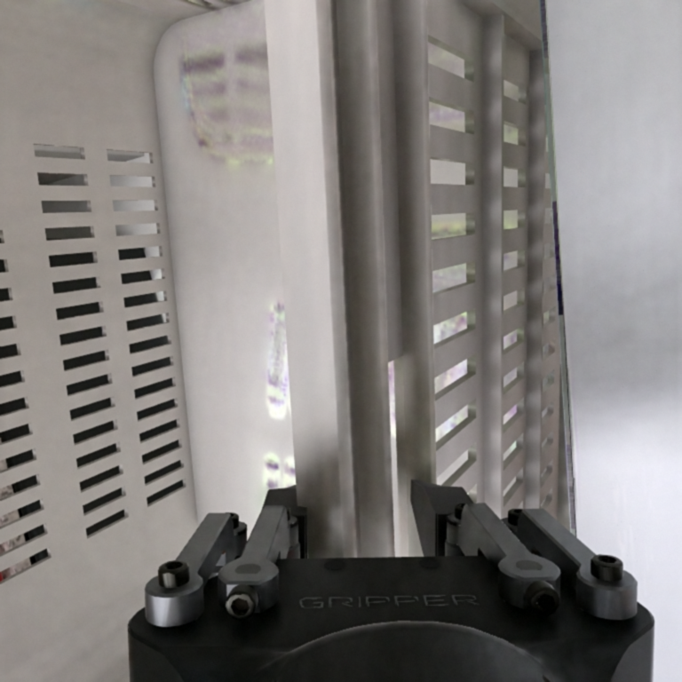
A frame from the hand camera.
Input: Where along the depth axis is the surface at x=160, y=554, counting from the camera? Roughly is fine.
Output: 60 centimeters.
Input: Which is closest to the camera between the surface at x=241, y=213 and the surface at x=392, y=350?
Output: The surface at x=392, y=350.
Input: Is the surface at x=535, y=128 less than 20 centimeters away from where the picture was taken?
Output: No.
Input: What depth would a depth sensor at the camera report for the surface at x=314, y=26? Roughly is fine.
Output: 15 centimeters.
Input: Roughly how far is the surface at x=160, y=554 from the surface at x=565, y=666 in the actual scene? Roughly is fine.
Output: 56 centimeters.
Input: Distance between the surface at x=181, y=490 and the surface at x=314, y=26 please
Roughly is fine.
Output: 54 centimeters.
Input: How far off is the surface at x=565, y=666 from whoever took this picture? Roughly is fine.
Output: 10 centimeters.
